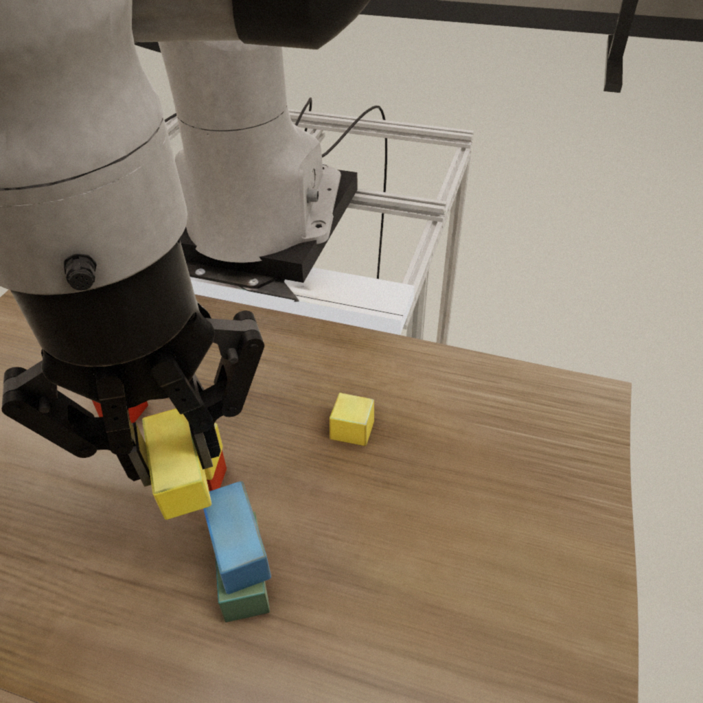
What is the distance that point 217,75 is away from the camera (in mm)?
555

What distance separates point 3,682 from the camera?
0.391m

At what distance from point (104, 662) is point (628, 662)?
330 millimetres

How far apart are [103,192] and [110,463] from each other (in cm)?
33.9

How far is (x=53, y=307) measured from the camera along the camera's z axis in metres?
0.254

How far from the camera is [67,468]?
506mm

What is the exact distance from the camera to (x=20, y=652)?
1.325 ft

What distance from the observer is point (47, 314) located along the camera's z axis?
0.847 ft

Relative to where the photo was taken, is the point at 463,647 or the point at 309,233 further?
the point at 309,233

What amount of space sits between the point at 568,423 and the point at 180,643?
0.343 meters

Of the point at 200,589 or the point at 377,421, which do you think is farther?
the point at 377,421

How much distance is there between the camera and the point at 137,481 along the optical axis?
0.496 meters

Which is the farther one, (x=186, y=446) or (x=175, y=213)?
(x=186, y=446)

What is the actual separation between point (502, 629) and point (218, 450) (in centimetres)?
21.7

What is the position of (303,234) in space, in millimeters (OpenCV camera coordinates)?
(-52, -128, 688)

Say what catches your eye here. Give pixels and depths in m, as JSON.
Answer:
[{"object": "blue bar", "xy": [228, 513], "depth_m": 0.407}, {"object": "yellow cube", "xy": [358, 421], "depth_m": 0.500}, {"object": "green block", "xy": [242, 606], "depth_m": 0.404}, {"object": "yellow bar", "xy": [173, 485], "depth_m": 0.365}]

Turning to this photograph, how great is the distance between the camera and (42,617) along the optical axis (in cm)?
42.0

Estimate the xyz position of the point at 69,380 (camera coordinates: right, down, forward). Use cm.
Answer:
(-13.9, 1.4, 31.0)
